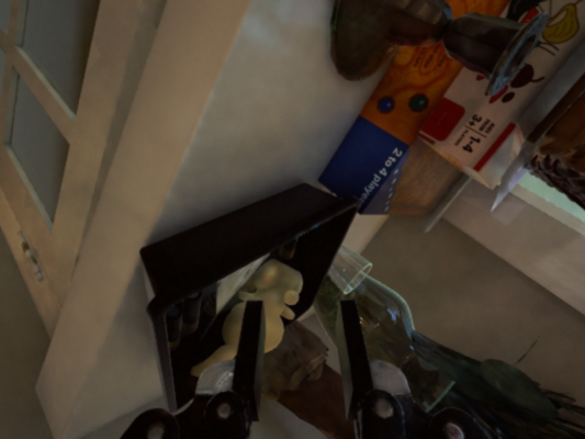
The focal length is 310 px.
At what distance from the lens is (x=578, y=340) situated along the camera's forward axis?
423 mm

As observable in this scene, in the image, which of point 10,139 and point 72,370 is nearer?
point 72,370

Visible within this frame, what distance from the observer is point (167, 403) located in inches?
9.40

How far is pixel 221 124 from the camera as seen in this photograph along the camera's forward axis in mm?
171

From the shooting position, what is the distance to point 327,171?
0.280 m

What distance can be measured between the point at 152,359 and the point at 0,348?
0.530 ft

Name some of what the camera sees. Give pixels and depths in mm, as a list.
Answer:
- dark candle holder [359,44]: 191 mm

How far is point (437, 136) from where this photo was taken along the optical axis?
0.741 ft

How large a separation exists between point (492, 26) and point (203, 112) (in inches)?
5.97

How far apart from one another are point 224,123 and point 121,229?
100 mm

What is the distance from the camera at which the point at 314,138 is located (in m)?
0.242

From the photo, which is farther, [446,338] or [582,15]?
[446,338]

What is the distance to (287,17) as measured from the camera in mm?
157

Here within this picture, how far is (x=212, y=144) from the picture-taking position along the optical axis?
0.176 meters

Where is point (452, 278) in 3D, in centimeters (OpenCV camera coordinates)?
(26.2, 9.6, 50.8)

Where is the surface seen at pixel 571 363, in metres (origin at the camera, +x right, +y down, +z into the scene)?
(0.385, 0.199, 0.428)

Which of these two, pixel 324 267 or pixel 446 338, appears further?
pixel 446 338

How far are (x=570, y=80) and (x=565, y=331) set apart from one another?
406 mm
